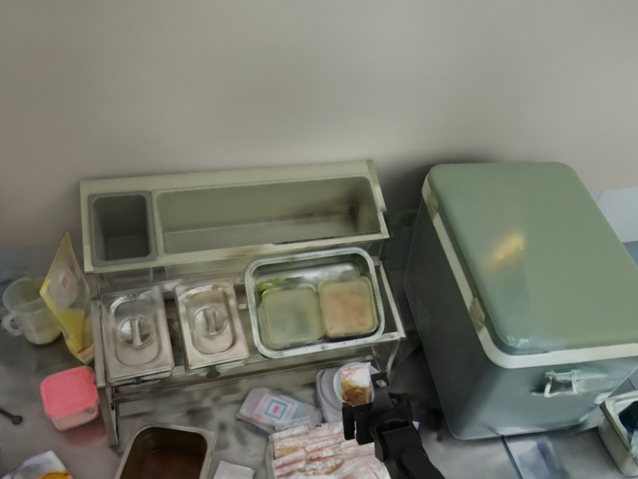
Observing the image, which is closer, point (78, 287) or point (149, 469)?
point (149, 469)

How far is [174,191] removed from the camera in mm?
1260

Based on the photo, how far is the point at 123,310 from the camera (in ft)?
3.960

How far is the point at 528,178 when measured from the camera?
1.406 m

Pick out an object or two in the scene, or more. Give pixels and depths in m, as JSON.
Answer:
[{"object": "cooler box lid", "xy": [573, 278], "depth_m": 1.206}, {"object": "steel rack", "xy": [203, 178], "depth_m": 1.285}, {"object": "green cool box", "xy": [560, 380], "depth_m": 1.174}]

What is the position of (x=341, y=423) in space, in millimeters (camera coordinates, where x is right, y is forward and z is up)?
(46, 1306, -377)

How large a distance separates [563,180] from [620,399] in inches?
19.66

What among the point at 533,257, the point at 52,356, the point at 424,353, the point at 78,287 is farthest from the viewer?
the point at 424,353

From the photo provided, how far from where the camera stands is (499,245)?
1.249m

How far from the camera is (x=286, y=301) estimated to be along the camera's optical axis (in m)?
1.229

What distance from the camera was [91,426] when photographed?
52.06 inches

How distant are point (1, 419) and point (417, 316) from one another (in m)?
0.923

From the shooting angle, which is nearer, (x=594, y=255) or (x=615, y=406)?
(x=594, y=255)

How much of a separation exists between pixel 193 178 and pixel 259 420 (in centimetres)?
51.8

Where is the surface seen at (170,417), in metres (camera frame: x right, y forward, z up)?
(-0.309, 1.351, -0.372)

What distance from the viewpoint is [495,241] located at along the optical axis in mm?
1255

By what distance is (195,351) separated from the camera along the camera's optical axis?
1176 mm

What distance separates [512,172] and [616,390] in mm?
592
